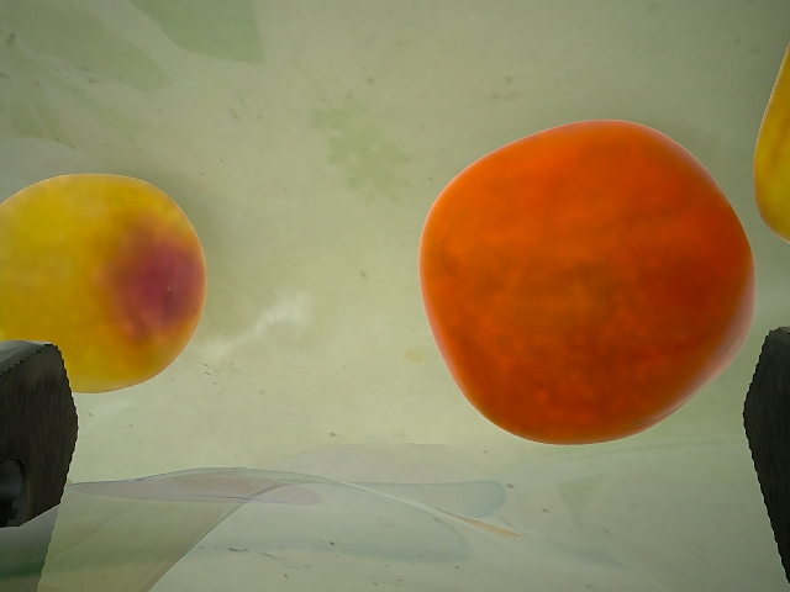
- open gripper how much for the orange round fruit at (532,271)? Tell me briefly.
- The orange round fruit at (532,271): about 2.6 inches.
